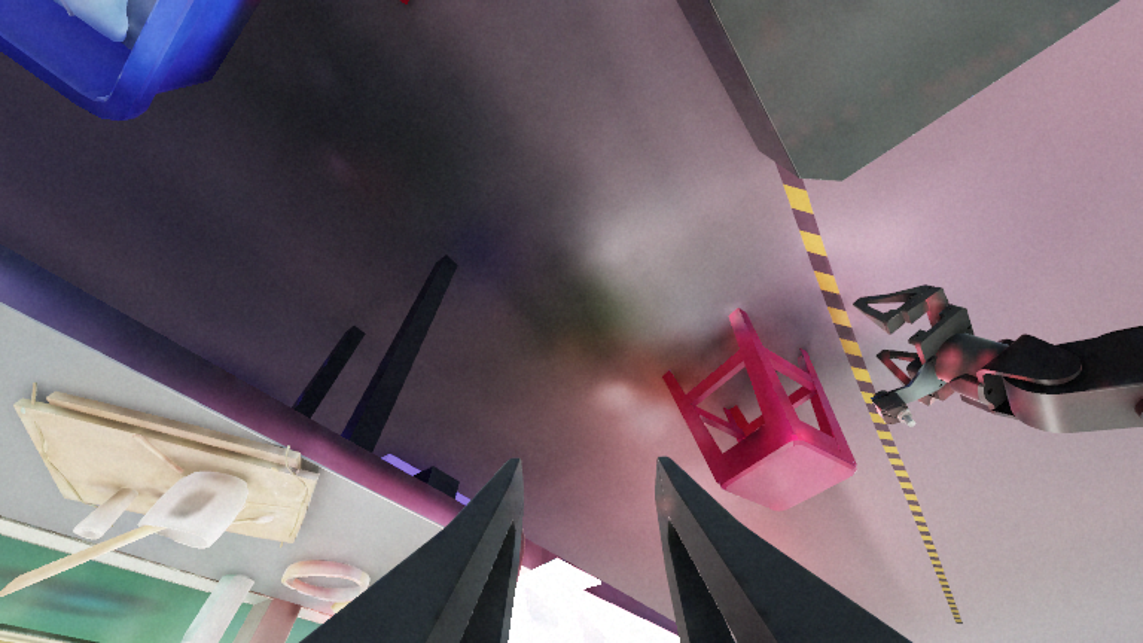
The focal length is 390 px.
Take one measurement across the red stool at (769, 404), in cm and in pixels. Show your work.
Actual size ≈ 45.7 cm
Opposite edges: (696, 442), (819, 379)
Size in pixels = sqrt((819 - 696)^2 + (442 - 379)^2) = 138 px
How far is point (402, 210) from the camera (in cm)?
105.8
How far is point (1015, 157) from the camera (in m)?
0.980
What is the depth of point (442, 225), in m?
1.085
